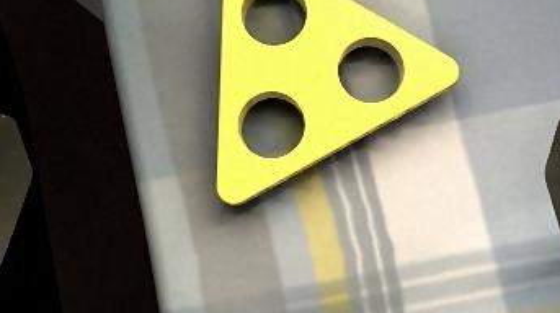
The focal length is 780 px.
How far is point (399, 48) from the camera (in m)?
0.151
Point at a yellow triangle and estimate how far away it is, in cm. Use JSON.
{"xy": [304, 61], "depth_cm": 15.1}
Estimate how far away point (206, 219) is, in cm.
15.6
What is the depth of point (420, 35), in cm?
16.1
